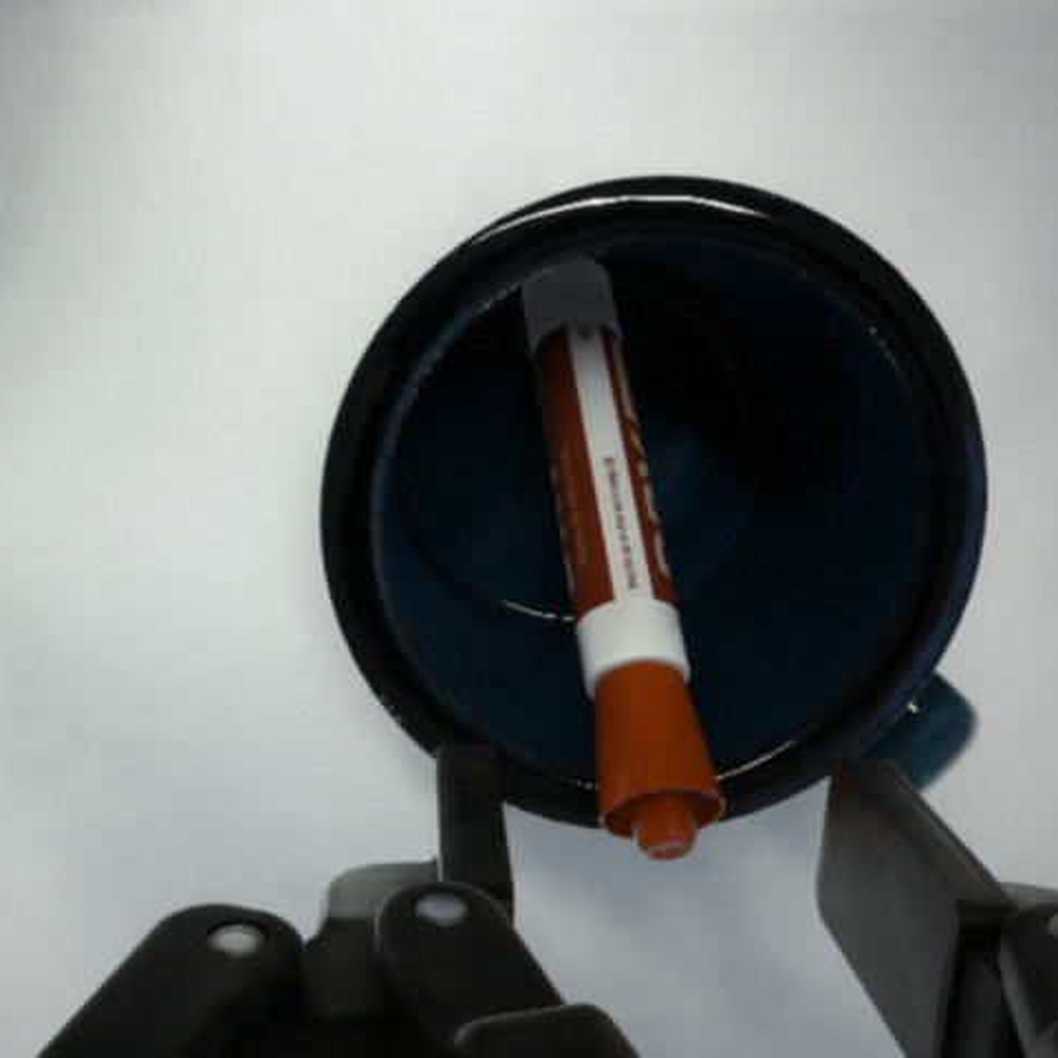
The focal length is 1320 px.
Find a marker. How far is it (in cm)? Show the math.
Pixel: (616, 470)
Opposite edges: (553, 484), (647, 467)
Span in pixels = √((647 − 553)² + (484 − 467)²) = 96 px
Real span ≈ 1.7 cm
Depth = focal length × real span / span in pixels = 1320 × 1.7 / 96 = 23.4 cm
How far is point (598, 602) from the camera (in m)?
0.216
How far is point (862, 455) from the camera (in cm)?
22.9
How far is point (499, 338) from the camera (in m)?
0.276
